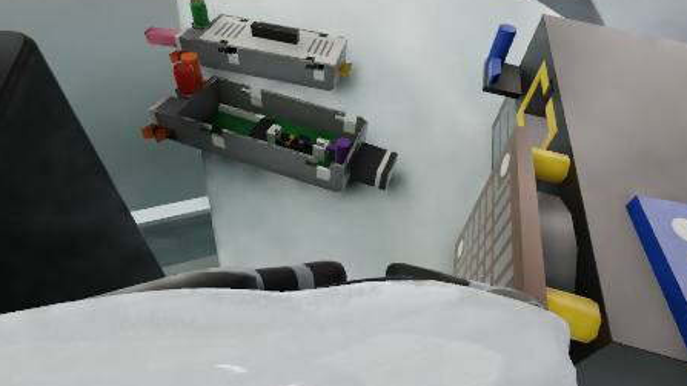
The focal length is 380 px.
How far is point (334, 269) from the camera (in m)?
0.125
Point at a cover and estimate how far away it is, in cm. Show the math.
Pixel: (278, 43)
Endpoints: (206, 30), (339, 54)
Size in pixels = sqrt((339 - 206)^2 + (54 - 30)^2) = 135 px
Actual size ≈ 15.1 cm
Depth = focal length * actual size / size in pixels = 380 * 15.1 / 135 = 42.5 cm
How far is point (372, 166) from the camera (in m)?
0.316
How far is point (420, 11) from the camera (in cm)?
59.9
